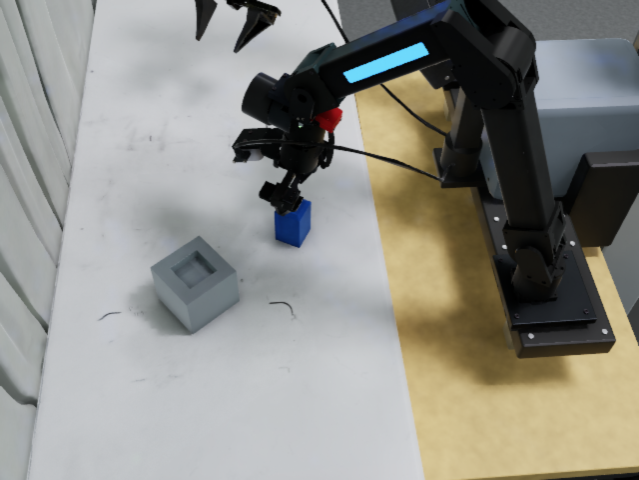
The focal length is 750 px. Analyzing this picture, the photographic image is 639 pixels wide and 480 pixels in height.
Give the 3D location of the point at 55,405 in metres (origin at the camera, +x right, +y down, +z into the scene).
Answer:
(-0.372, 0.233, 1.060)

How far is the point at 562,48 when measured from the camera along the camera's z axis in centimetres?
111.5

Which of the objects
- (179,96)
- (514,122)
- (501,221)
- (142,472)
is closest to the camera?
(514,122)

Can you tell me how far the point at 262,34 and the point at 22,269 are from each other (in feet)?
2.555

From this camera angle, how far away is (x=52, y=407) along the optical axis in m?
1.058

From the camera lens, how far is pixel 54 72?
4.179 ft

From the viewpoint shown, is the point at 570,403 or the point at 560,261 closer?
the point at 560,261

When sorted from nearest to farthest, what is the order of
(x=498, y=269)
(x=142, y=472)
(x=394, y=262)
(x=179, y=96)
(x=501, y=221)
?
(x=142, y=472), (x=498, y=269), (x=501, y=221), (x=394, y=262), (x=179, y=96)

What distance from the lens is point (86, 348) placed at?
111.7 centimetres

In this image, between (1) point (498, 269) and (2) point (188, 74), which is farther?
(2) point (188, 74)

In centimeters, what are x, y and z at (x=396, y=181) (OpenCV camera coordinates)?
(14.1, -10.7, 137.3)

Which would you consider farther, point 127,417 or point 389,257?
point 389,257

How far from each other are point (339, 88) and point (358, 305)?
1.258ft

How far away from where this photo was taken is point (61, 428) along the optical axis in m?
1.039

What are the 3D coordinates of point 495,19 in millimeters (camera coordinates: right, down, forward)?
(195, -244, 833)

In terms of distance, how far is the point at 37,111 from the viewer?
1.164 metres

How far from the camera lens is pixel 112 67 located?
1.512 m

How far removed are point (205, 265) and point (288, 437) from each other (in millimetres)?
284

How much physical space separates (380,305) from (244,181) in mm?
345

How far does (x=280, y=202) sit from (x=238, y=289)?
17.2cm

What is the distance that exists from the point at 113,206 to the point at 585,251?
81.1cm

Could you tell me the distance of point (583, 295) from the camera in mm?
1058

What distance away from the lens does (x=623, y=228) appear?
1.257 meters
